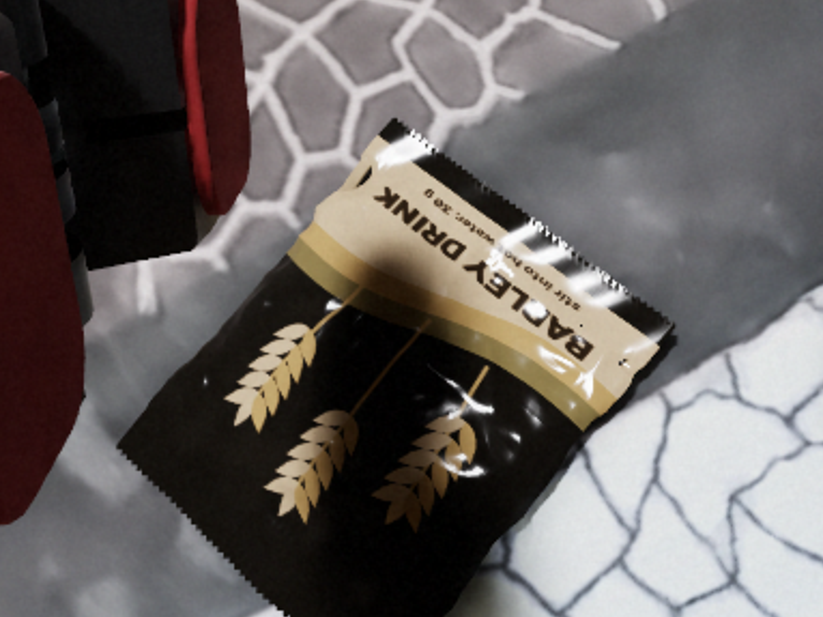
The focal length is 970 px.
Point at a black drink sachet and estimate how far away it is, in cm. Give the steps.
Location: (420, 400)
Edge pixels: (245, 579), (528, 215)
Size in the image = √((528 − 245)² + (579 − 215)²) = 461 px
True size ≈ 12.1 cm
Depth = focal length × true size / size in the image = 970 × 12.1 / 461 = 25.5 cm
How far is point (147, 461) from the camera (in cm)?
26.6
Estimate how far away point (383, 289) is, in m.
0.258
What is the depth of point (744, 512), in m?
0.240
